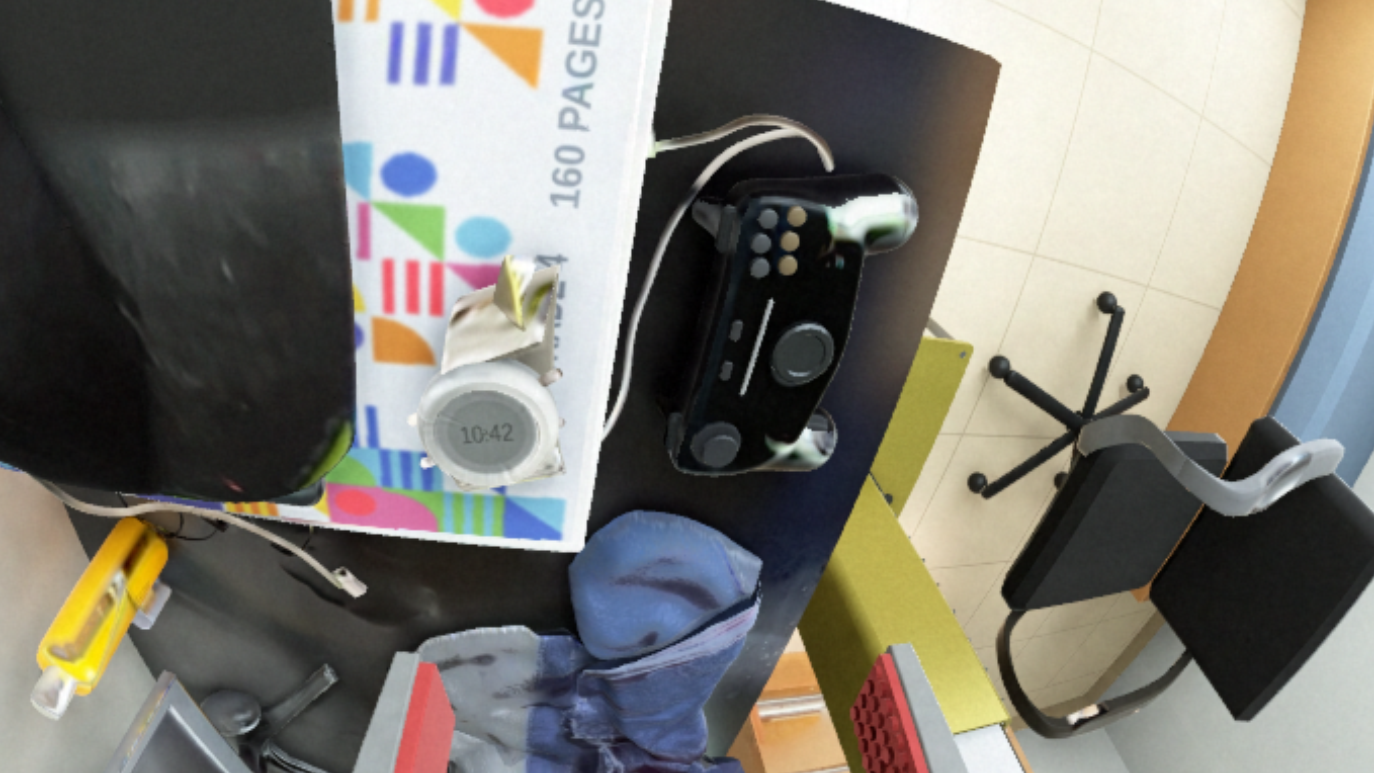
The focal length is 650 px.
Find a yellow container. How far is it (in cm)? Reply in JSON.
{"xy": [130, 559], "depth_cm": 31.9}
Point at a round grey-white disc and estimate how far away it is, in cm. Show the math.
Position in the image: (470, 432)
Endpoints: (482, 289), (488, 487)
Size in the image = sqrt((488 - 482)^2 + (487 - 289)^2) = 198 px
Physical size: about 5.7 cm
Distance from the camera = focal length * physical size / size in the image = 650 * 5.7 / 198 = 18.7 cm
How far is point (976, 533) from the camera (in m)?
1.603
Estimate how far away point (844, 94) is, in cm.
26.7
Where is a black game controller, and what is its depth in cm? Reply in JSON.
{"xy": [808, 272], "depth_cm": 26.4}
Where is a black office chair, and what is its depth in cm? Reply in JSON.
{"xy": [1265, 606], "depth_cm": 78.9}
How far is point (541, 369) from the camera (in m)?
0.201
